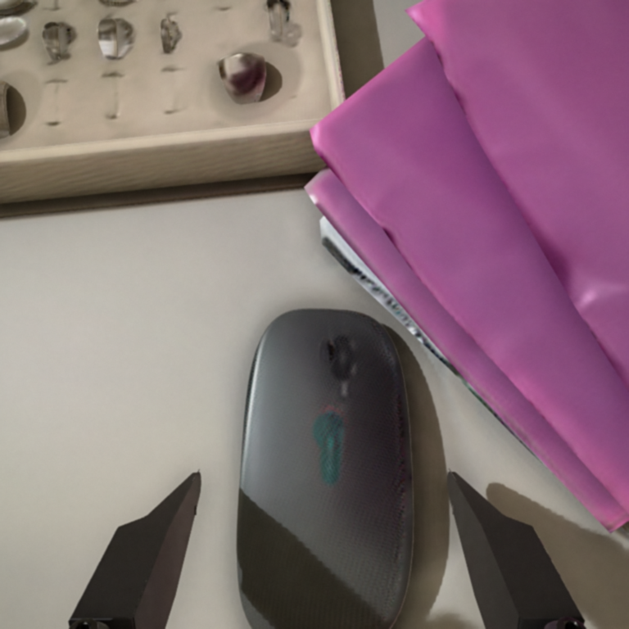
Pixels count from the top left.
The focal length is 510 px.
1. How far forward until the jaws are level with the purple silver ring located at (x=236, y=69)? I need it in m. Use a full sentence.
Along the tool axis, the purple silver ring located at (x=236, y=69) sits beyond the tool tip by 0.061 m.
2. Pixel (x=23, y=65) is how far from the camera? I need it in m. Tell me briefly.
The range from the camera to pixel (x=23, y=65) is 0.195 m.
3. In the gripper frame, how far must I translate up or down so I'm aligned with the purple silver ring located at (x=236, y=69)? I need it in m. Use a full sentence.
The vertical component of the purple silver ring located at (x=236, y=69)'s offset from the gripper axis, in the wrist image, is 0.126 m up.
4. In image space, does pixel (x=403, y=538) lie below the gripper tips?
Yes.
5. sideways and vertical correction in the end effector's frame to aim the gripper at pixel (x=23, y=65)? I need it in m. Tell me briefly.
Move the gripper 0.114 m left and 0.129 m up.
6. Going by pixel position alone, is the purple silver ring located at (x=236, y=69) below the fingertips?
No.
